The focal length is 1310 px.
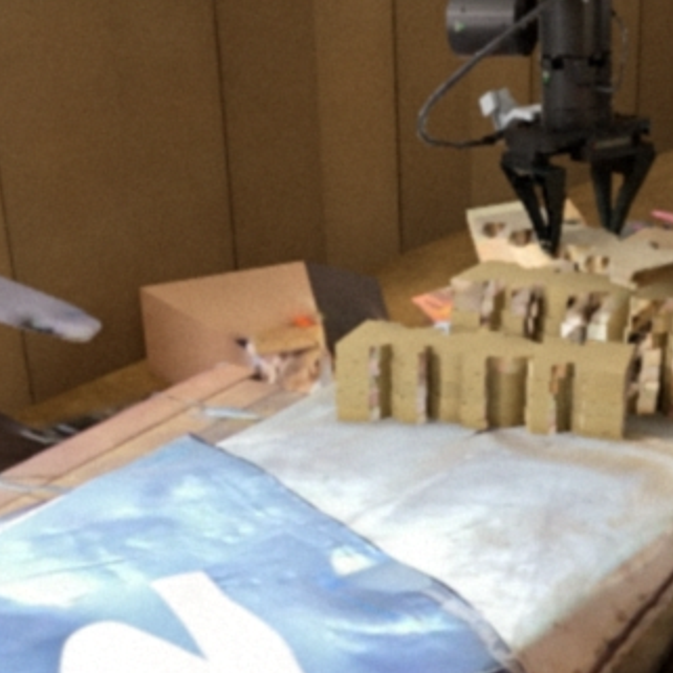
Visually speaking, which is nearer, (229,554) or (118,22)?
(229,554)

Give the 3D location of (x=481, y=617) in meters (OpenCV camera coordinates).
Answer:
(0.085, 0.165, 0.762)

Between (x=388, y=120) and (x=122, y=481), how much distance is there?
1353 mm

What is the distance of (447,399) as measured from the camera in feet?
3.439

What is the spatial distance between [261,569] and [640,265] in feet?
1.263

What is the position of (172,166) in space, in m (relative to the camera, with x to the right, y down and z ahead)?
(-0.232, -0.240, 1.886)

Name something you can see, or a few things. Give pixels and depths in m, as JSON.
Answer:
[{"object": "notched wooden block", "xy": [602, 290], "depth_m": 1.063}]

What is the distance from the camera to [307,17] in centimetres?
202.0

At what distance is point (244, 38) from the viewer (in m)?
1.934

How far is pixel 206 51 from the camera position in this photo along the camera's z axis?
189.3 cm

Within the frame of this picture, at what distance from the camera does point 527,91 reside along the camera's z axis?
2.491 m

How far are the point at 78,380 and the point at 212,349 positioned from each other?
0.783ft

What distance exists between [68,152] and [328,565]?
1.045m

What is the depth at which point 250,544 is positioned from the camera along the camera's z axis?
86.0 cm

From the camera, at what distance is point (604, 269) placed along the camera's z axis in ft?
3.384

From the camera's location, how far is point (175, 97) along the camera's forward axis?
6.122 feet

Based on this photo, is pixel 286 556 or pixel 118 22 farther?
pixel 118 22

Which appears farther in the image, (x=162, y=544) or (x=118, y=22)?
(x=118, y=22)
